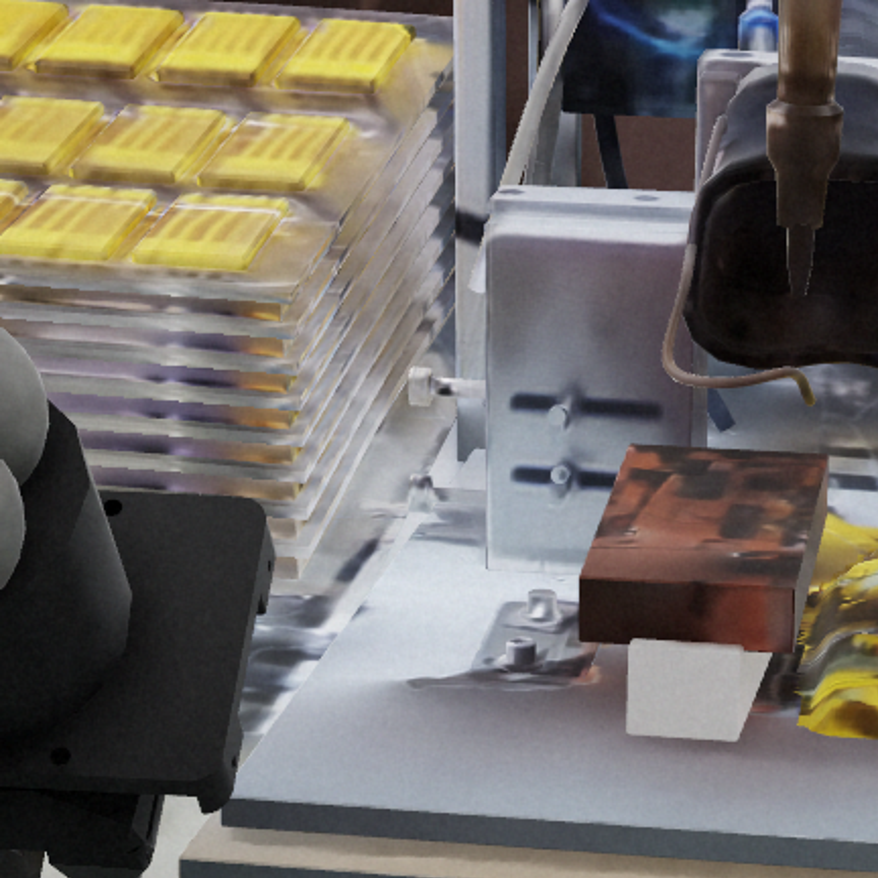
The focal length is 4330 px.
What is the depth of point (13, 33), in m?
1.270
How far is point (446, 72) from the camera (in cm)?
126.5
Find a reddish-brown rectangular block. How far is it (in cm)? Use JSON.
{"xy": [659, 529], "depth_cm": 98.7}
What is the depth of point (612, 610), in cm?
96.2
